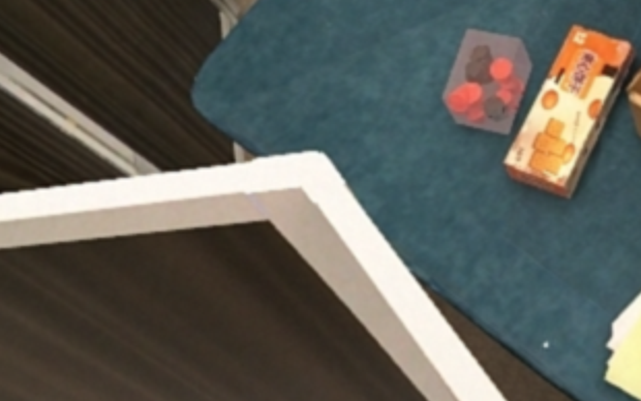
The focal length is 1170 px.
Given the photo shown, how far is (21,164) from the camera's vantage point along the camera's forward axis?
1.485 meters

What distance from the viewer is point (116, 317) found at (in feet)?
2.384

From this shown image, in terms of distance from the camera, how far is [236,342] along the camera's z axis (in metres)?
0.765

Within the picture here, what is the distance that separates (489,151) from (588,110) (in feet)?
0.512

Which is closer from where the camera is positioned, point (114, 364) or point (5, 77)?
point (114, 364)

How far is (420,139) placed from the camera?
1.649m

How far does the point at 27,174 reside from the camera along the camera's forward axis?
4.878 ft

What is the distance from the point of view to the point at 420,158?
5.377 ft

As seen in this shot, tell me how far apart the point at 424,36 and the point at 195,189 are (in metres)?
1.200

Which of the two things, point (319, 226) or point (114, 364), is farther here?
point (114, 364)

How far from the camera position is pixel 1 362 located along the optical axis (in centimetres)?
82.6

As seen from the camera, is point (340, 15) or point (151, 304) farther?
point (340, 15)

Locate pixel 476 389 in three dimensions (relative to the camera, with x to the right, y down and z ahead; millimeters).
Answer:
(63, 76, 468)

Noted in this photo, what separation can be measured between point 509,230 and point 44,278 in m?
0.979

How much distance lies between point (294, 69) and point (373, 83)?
0.130m

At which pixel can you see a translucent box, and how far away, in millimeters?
(489, 79), 1548 millimeters

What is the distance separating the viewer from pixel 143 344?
0.776m

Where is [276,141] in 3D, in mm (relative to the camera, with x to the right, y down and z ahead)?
(-65, -86, 1729)

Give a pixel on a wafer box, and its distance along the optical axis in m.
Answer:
(538, 156), 1.521 m
